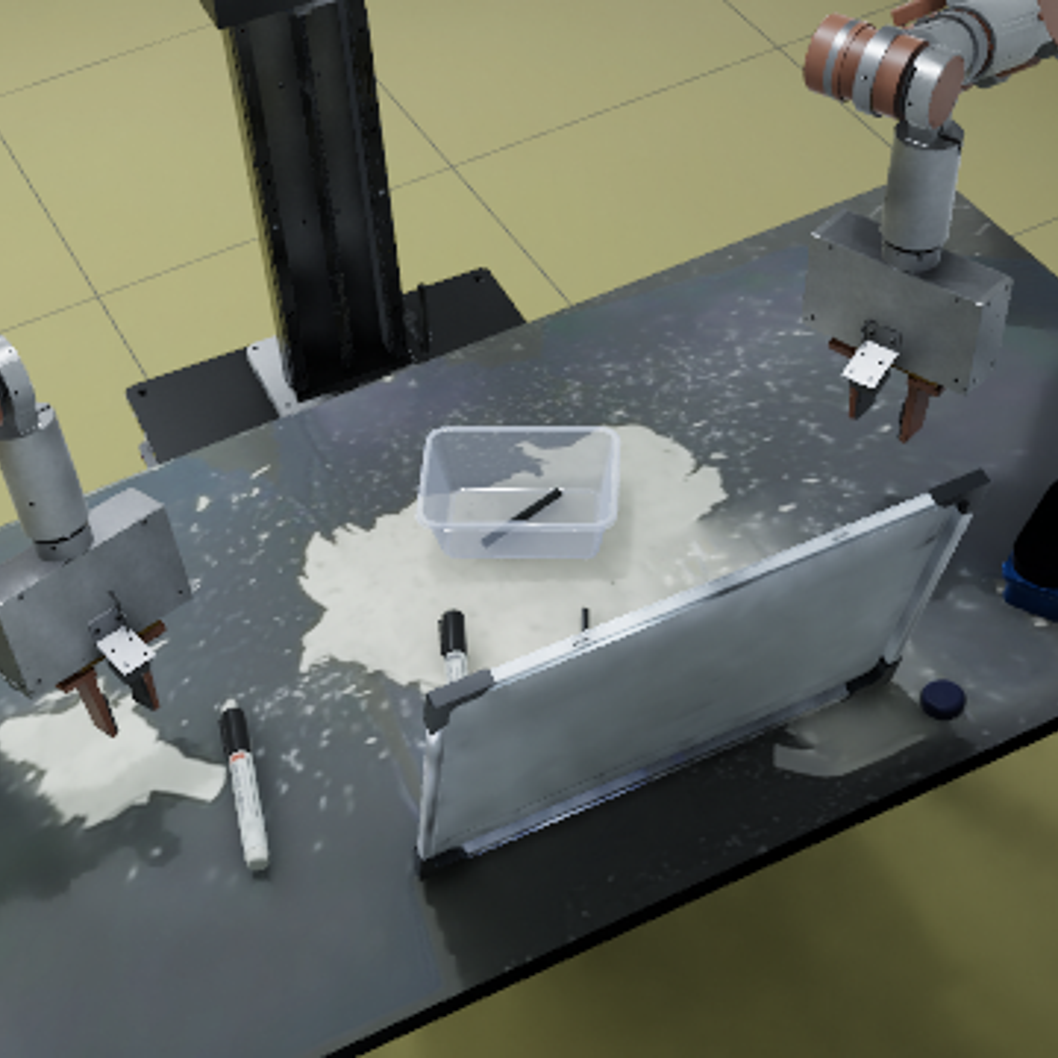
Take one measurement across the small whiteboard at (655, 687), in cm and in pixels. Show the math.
Physical size: about 40.0 cm
Edge pixels: (423, 786), (945, 564)
Apparent size = sqrt((945 - 423)^2 + (786 - 564)^2) = 567 px
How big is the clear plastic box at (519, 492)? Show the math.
Physical size: about 16.1 cm
Edge pixels: (420, 492), (616, 492)
Apparent size = 616 - 420 = 196 px
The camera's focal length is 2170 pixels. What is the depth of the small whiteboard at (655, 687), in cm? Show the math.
Depth = focal length * physical size / apparent size = 2170 * 40.0 / 567 = 153.1 cm
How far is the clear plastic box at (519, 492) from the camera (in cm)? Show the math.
Depth = focal length * physical size / apparent size = 2170 * 16.1 / 196 = 178.2 cm
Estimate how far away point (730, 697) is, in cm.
157.2
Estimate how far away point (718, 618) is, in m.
1.427
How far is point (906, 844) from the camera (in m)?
2.462
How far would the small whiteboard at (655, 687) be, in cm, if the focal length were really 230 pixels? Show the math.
Depth = focal length * physical size / apparent size = 230 * 40.0 / 567 = 16.2 cm
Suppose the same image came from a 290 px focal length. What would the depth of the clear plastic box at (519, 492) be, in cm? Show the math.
Depth = focal length * physical size / apparent size = 290 * 16.1 / 196 = 23.8 cm
